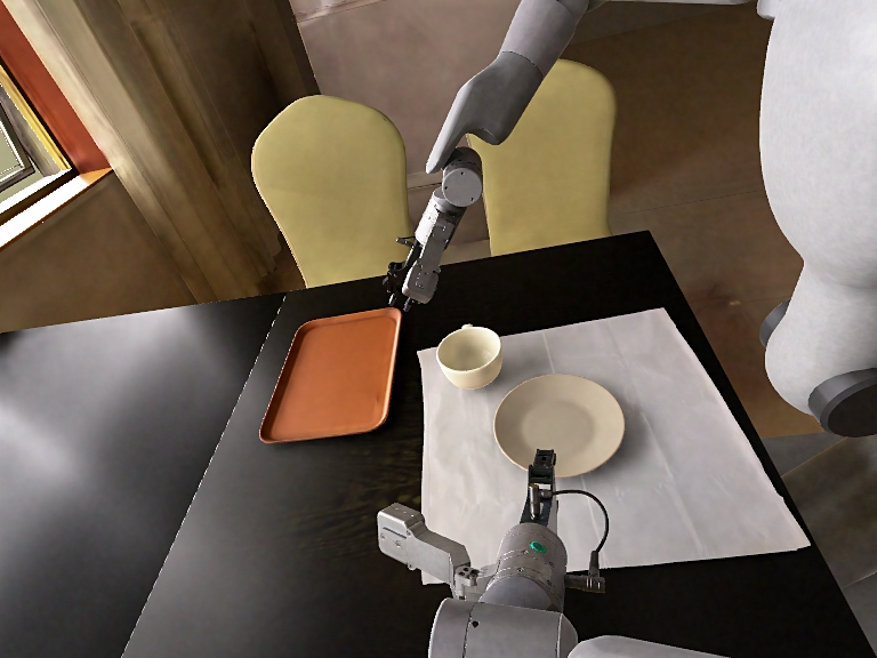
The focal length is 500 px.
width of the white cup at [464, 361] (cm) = 10.2
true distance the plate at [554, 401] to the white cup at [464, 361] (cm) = 16.8
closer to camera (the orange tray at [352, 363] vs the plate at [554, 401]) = plate
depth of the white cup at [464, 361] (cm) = 83.2
